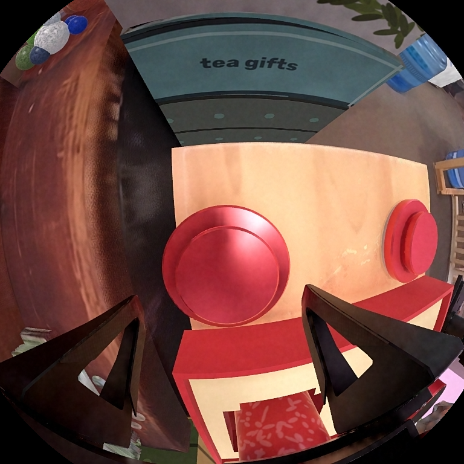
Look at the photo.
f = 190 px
Measure how far the teal carton at [231, 46] is from the gripper's fingertips.
Options: 22.7 centimetres | 11.5 centimetres | 5.8 centimetres
22.7 centimetres
Can you tell me the distance from the gripper's fingers to the red lid at [202, 279]?
Options: 2.9 centimetres | 4.5 centimetres | 7.0 centimetres | 10.9 centimetres
2.9 centimetres
Where is pixel [306, 33] relative to my fingertips, in my own frame?
Options: right 8.6 centimetres / down 20.2 centimetres / forward 9.9 centimetres | right 8.6 centimetres / up 20.2 centimetres / forward 9.9 centimetres | left 8.6 centimetres / up 20.2 centimetres / forward 9.9 centimetres | left 8.6 centimetres / down 20.2 centimetres / forward 9.9 centimetres
right 8.6 centimetres / up 20.2 centimetres / forward 9.9 centimetres
